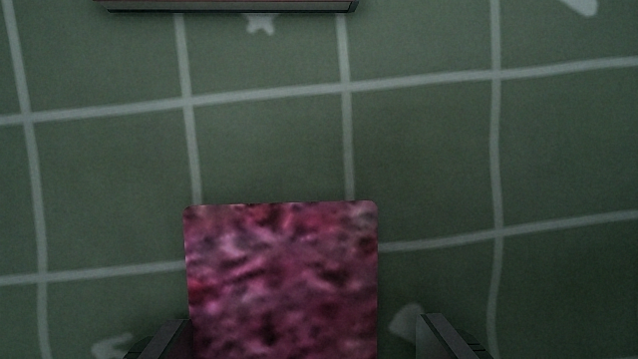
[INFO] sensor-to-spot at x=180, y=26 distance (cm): 14.5
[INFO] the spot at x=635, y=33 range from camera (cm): 15.2
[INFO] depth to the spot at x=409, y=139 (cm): 15.1
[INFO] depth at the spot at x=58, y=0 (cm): 14.3
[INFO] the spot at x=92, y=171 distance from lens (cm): 14.7
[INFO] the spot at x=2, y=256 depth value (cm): 14.8
